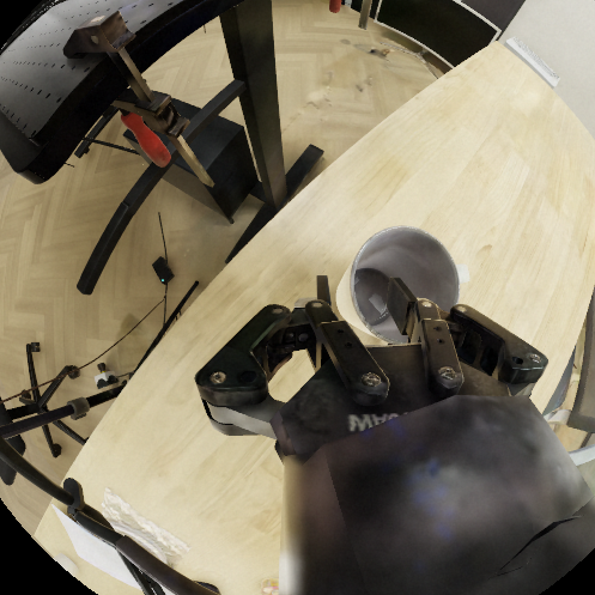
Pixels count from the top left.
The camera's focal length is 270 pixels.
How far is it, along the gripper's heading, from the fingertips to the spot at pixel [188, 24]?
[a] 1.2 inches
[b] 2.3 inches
b
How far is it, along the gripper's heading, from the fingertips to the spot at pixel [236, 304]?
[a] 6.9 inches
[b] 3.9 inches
b
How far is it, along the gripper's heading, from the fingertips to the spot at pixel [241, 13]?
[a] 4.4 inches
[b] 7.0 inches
b
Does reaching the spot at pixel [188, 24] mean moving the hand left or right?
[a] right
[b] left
b
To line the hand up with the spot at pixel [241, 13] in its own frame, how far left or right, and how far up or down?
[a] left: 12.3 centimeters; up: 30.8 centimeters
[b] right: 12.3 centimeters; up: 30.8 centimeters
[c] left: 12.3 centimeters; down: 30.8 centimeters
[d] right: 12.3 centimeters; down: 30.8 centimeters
a
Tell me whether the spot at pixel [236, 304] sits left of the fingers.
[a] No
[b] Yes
b
